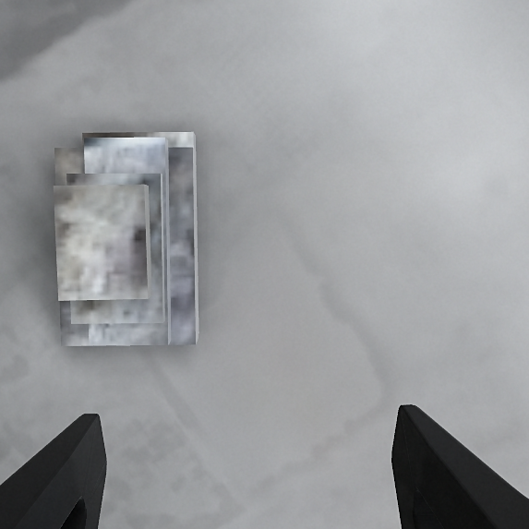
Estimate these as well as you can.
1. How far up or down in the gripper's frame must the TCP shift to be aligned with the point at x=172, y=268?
Down by 1.0 inches
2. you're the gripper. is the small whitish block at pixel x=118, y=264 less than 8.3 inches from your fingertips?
Yes
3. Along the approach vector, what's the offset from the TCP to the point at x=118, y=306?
3.7 inches
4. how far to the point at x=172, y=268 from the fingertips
4.6 inches
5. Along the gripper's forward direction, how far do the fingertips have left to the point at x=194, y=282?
4.3 inches
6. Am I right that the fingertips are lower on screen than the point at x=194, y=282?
Yes
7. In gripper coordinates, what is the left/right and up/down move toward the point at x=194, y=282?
Left by 0.8 inches, down by 1.2 inches
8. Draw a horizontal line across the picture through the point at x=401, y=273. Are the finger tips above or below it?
Below
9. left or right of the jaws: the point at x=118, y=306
Left
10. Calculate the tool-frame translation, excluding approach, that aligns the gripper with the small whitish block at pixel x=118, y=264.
Left by 1.7 inches, down by 0.6 inches
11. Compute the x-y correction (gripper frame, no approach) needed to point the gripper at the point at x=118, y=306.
Left by 1.8 inches, down by 1.3 inches
